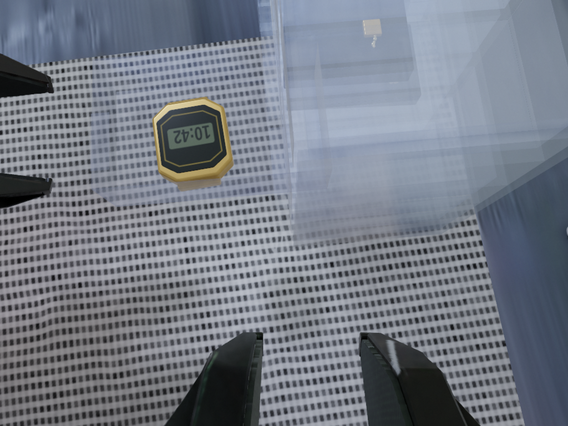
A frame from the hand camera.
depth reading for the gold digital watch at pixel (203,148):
19.5 cm
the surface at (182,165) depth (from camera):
19.4 cm
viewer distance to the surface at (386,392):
7.8 cm
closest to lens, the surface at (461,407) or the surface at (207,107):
the surface at (461,407)
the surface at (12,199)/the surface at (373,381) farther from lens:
the surface at (12,199)
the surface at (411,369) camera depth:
7.5 cm
